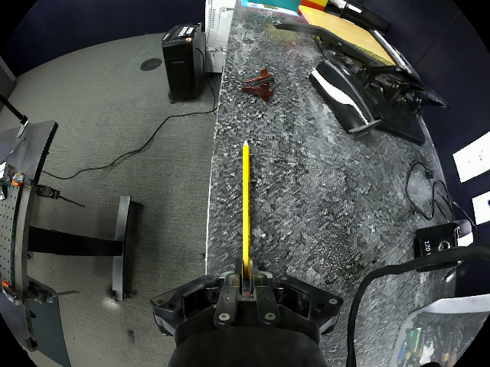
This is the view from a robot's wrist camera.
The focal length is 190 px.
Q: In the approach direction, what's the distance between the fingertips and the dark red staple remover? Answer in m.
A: 0.104 m
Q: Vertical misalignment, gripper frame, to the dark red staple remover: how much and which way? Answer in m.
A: up 0.263 m
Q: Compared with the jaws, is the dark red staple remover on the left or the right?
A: right
